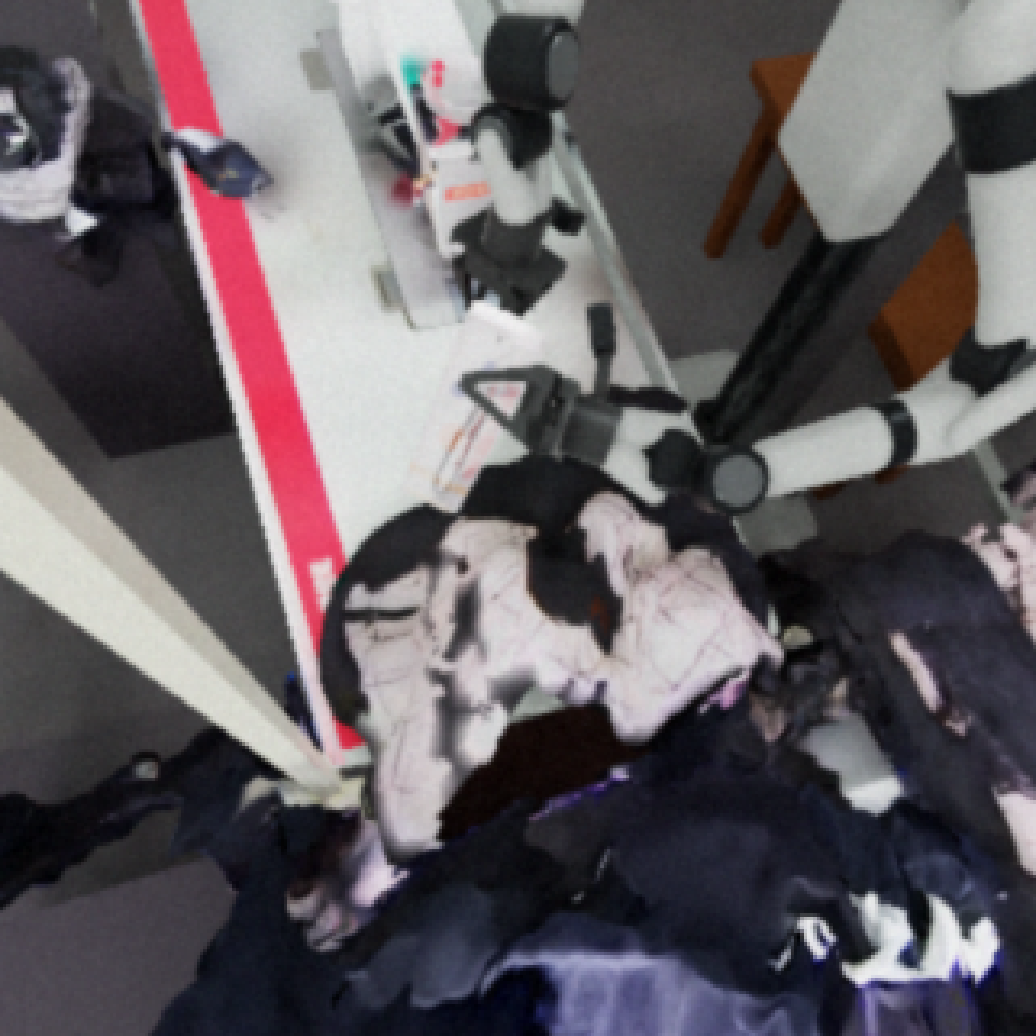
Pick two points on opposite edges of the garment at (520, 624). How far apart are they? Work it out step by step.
True span ≈ 49.7 cm
Opposite edges: (335, 716), (731, 522)
Apparent span = √((731 − 335)² + (716 − 522)²) = 441 px
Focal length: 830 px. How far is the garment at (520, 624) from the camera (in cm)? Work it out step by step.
Depth = focal length × true span / apparent span = 830 × 49.7 / 441 = 93.5 cm
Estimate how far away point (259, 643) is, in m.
1.661
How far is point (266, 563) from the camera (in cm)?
171.3
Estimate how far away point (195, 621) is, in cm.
36.0
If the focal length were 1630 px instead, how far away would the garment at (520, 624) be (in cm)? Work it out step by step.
Depth = focal length × true span / apparent span = 1630 × 49.7 / 441 = 183.7 cm
